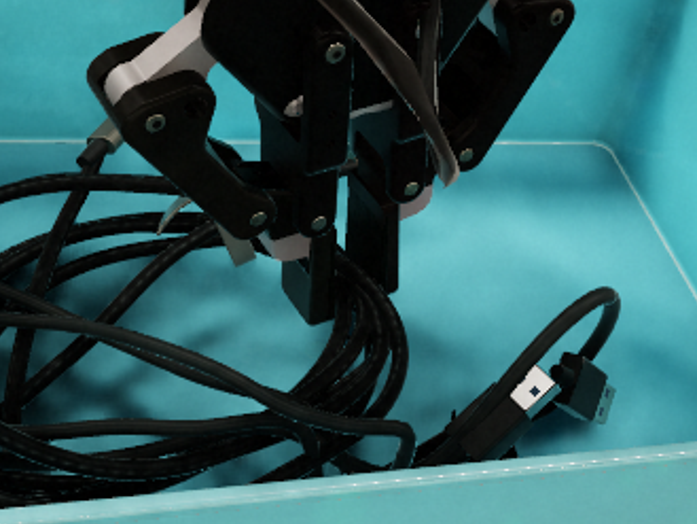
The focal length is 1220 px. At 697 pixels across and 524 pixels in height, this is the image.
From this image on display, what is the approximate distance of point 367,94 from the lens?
320 mm

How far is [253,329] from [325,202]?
0.068m

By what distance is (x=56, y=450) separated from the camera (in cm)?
29.9

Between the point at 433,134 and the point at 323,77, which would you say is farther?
the point at 323,77

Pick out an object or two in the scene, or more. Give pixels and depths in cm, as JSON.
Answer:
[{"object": "black cable", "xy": [494, 425], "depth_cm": 33.1}]

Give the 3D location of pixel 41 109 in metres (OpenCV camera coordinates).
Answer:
(-0.106, -0.053, 0.435)

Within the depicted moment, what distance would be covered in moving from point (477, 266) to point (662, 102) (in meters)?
0.107

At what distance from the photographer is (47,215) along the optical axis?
41.3 cm

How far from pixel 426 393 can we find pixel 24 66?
17.7cm

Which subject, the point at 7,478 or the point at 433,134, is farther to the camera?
the point at 7,478

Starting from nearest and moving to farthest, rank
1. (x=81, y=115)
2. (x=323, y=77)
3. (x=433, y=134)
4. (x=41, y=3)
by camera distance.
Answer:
(x=433, y=134)
(x=323, y=77)
(x=41, y=3)
(x=81, y=115)

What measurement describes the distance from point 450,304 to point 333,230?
0.250 feet

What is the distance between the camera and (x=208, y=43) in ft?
0.955

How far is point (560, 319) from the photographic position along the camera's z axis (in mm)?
336

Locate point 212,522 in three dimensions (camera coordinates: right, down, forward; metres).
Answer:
(-0.025, 0.048, 0.230)

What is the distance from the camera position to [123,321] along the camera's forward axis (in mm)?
382

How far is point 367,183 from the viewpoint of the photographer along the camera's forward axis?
360 mm

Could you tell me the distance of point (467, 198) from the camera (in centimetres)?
45.6
